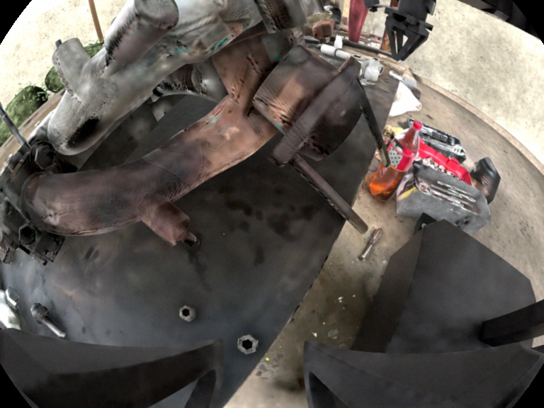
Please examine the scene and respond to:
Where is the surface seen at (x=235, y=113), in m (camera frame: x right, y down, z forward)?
(-0.025, -0.063, 0.141)

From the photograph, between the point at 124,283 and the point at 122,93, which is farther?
the point at 124,283

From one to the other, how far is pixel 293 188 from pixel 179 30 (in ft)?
0.45

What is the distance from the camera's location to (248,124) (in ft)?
0.47

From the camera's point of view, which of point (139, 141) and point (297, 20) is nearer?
point (297, 20)

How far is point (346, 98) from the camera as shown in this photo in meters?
0.10

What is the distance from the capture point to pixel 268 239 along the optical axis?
14.8cm

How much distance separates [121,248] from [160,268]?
0.140ft

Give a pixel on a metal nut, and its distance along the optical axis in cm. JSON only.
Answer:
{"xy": [241, 348], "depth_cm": 10.1}

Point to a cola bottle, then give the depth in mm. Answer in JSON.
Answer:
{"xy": [405, 154], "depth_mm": 588}

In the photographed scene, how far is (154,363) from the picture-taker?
2.8 centimetres

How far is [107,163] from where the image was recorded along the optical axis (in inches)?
5.37

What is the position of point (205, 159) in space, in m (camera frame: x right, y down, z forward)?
(-0.043, -0.029, 0.132)

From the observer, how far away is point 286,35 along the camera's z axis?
98mm

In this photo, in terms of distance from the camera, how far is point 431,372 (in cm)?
1.7

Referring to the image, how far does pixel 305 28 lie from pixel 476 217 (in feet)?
2.91

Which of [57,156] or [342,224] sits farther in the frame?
[342,224]

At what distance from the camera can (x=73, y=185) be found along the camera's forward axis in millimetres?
80

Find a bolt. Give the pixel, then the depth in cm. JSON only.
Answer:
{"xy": [61, 332], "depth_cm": 8.9}

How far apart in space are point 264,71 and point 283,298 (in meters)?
0.14
